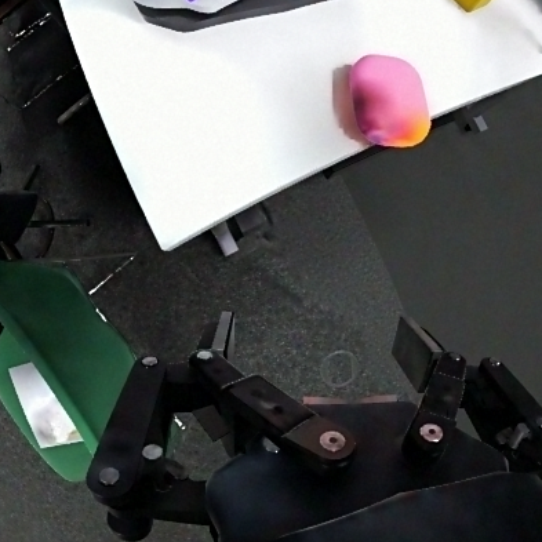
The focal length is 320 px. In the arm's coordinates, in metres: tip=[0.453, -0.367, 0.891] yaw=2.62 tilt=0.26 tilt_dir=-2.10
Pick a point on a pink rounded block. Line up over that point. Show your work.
Pink rounded block: at (386, 111)
Spot straight below the gripper: (267, 270)
Error right in the image ≈ 0.079 m
Error up in the image ≈ 0.178 m
Image right, in the arm's axes = (cos(yaw), sin(yaw)) = (cos(2.62), sin(2.62)) = (-0.867, 0.498)
Image up, in the arm's axes = (-sin(yaw), cos(yaw)) = (-0.498, -0.867)
Move = error right · image right + error up · image up = 0.079 · (-0.867, 0.498) + 0.178 · (-0.498, -0.867) = (-0.157, -0.115) m
Goal = tip + move = (0.453, -0.367) + (-0.157, -0.115) = (0.296, -0.482) m
Length of the move = √((-0.157)² + (-0.115)²) = 0.195 m
Lined up to begin with (within 0.02 m)? 0.195 ≥ 0.02, so no
